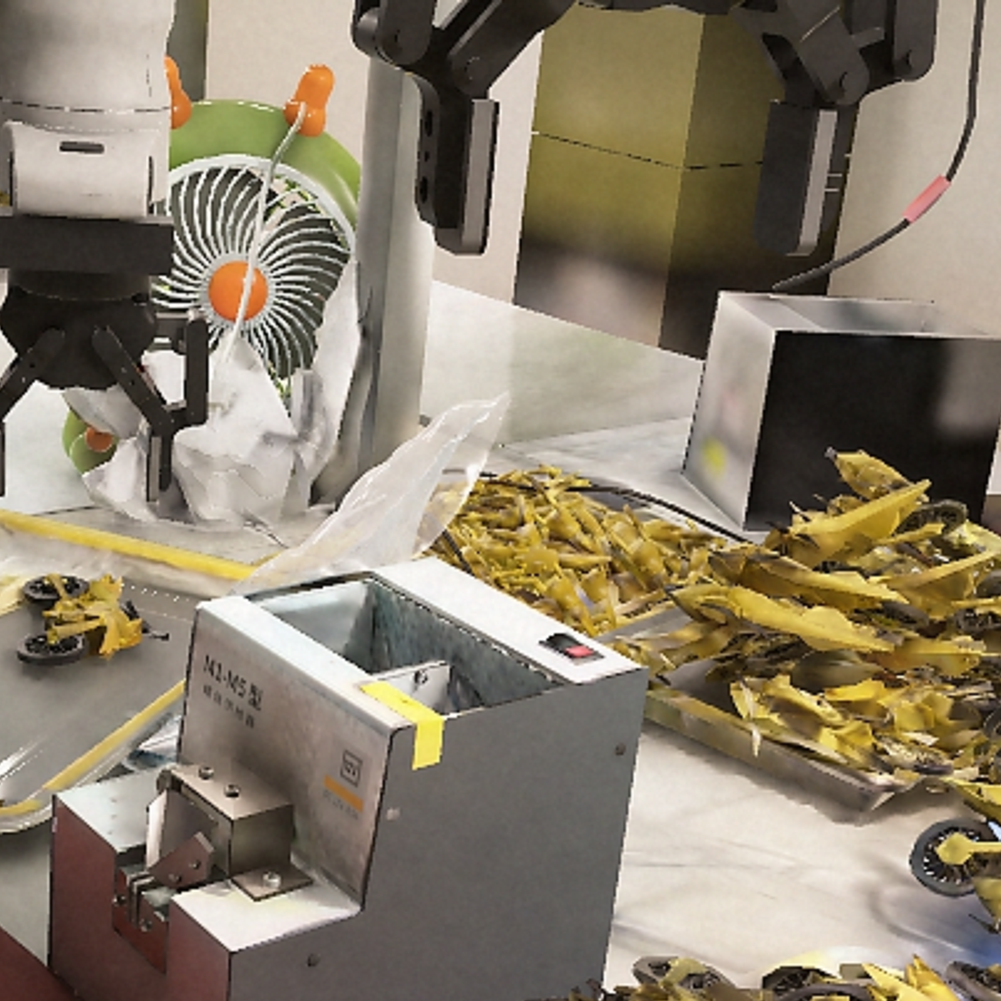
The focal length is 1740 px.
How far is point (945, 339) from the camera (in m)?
1.191
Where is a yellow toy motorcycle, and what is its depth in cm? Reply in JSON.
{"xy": [110, 632], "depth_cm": 93.0}
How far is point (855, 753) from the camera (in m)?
0.818
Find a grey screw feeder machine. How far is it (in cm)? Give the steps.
Pixel: (450, 858)
Edges: (47, 944), (645, 700)
Span in pixels = √((645 − 47)² + (944 − 700)²) = 646 px
True span ≈ 24.0 cm
Depth = focal length × true span / span in pixels = 1740 × 24.0 / 646 = 64.6 cm
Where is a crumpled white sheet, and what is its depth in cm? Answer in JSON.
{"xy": [324, 460], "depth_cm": 113.7}
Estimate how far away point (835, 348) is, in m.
1.184
